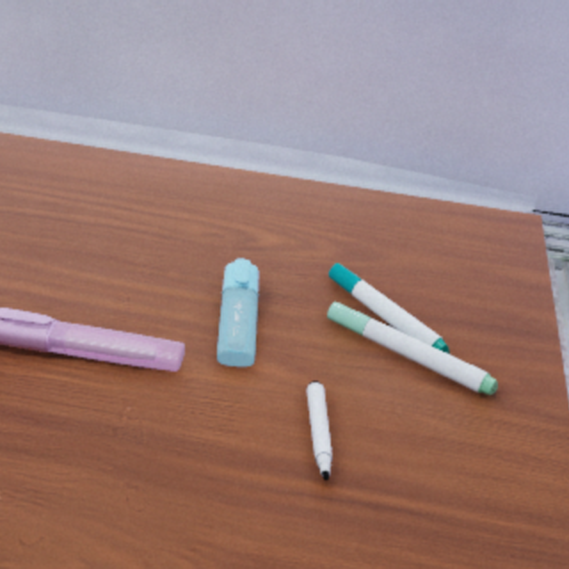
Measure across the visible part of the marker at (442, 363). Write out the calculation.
Real span ≈ 9.4 cm
Opposite edges: (364, 325), (496, 389)
Span in the image = √((496 - 364)² + (389 - 325)²) = 147 px
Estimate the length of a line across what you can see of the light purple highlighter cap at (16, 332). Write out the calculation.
Real span ≈ 2.1 cm
Opposite edges: (14, 346), (21, 311)
Span in the image = √((21 - 14)² + (346 - 311)²) = 36 px
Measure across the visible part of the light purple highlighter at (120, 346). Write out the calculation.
Real span ≈ 8.2 cm
Opposite edges: (46, 335), (183, 357)
Span in the image = √((183 - 46)² + (357 - 335)²) = 139 px
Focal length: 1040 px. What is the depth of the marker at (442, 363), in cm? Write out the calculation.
Distance from the camera = focal length × real span / span in the image = 1040 × 9.4 / 147 = 66.5 cm
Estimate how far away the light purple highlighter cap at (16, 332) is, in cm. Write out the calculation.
Distance from the camera = focal length × real span / span in the image = 1040 × 2.1 / 36 = 60.7 cm
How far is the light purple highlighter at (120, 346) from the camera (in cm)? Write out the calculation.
Distance from the camera = focal length × real span / span in the image = 1040 × 8.2 / 139 = 61.4 cm
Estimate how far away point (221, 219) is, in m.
0.825
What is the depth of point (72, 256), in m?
0.741
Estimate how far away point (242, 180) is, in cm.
90.8
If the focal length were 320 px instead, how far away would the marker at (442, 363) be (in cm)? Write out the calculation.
Distance from the camera = focal length × real span / span in the image = 320 × 9.4 / 147 = 20.5 cm
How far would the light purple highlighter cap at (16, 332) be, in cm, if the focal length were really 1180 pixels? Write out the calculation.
Distance from the camera = focal length × real span / span in the image = 1180 × 2.1 / 36 = 68.8 cm
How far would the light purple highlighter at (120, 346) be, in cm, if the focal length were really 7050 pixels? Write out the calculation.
Distance from the camera = focal length × real span / span in the image = 7050 × 8.2 / 139 = 415.9 cm
